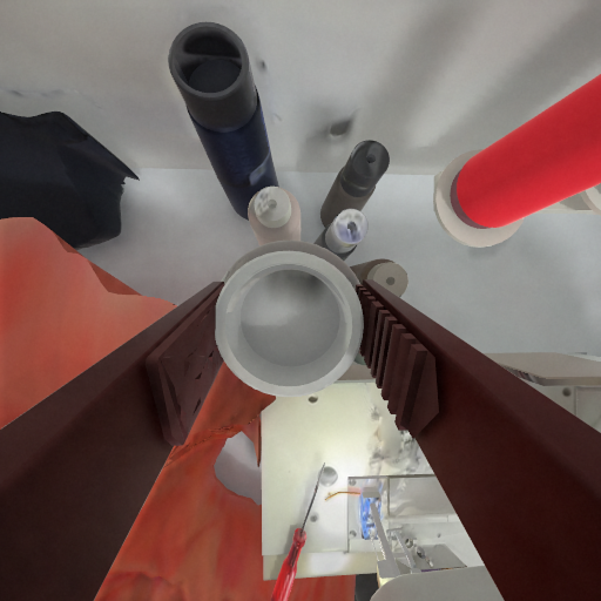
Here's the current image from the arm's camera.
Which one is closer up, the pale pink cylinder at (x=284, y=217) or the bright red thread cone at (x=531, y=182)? the bright red thread cone
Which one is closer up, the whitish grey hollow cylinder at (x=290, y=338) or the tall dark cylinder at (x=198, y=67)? the whitish grey hollow cylinder
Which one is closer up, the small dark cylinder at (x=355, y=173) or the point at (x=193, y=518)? the small dark cylinder at (x=355, y=173)
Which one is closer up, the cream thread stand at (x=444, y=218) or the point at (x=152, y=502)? the cream thread stand at (x=444, y=218)
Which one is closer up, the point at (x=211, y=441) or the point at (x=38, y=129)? the point at (x=38, y=129)
